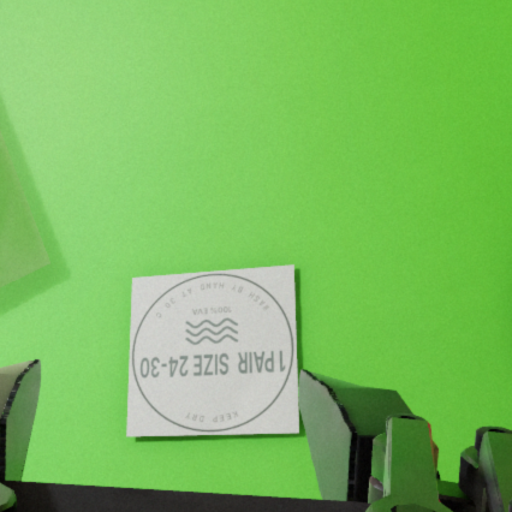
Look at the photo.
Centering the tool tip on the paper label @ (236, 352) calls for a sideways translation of 2 cm right.
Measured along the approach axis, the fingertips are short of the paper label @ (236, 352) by 8 cm.
